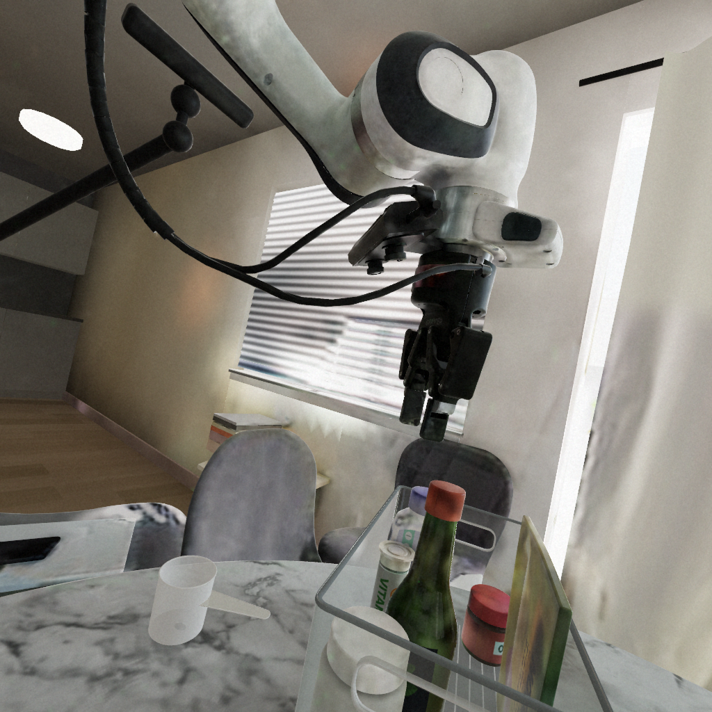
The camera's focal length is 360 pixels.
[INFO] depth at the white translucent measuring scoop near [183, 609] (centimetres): 29.2
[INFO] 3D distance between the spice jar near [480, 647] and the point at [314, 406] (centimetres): 153.2
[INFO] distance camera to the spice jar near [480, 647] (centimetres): 33.7
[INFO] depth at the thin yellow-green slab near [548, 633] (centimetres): 18.4
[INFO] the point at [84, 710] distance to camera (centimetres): 23.1
